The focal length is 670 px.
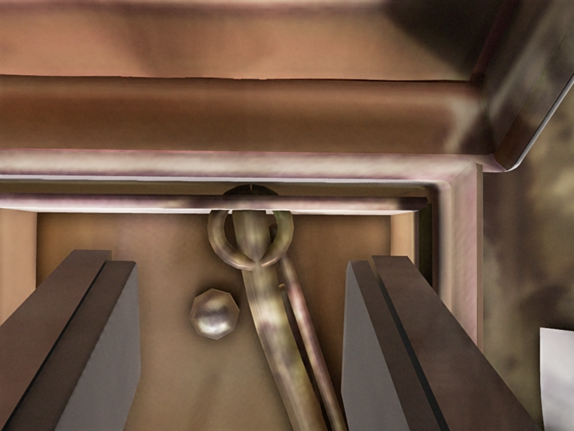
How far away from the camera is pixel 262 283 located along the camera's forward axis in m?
0.095

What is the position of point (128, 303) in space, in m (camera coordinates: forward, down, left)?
(0.068, 0.009, 0.016)

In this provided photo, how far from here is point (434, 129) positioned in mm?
89

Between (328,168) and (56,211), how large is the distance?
0.151ft

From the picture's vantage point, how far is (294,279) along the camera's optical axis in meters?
0.098

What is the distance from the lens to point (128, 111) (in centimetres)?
8.8

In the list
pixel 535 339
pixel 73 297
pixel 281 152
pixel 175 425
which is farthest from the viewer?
pixel 535 339

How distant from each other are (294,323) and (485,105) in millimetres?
43

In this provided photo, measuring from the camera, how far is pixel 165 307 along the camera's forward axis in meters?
0.110

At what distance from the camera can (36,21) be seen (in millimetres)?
75

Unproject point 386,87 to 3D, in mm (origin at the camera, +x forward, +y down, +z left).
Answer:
(92, -17, -14)

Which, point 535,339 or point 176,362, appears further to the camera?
point 535,339

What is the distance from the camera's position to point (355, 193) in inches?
4.63

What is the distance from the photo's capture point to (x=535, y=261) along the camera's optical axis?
146 millimetres

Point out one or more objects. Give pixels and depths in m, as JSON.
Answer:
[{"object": "round stud", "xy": [209, 310], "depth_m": 0.105}, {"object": "hair clip", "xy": [281, 325], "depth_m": 0.097}]

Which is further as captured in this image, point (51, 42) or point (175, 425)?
point (175, 425)

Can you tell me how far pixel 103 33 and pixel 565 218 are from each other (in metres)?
0.110

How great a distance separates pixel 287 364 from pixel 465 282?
2.8 centimetres
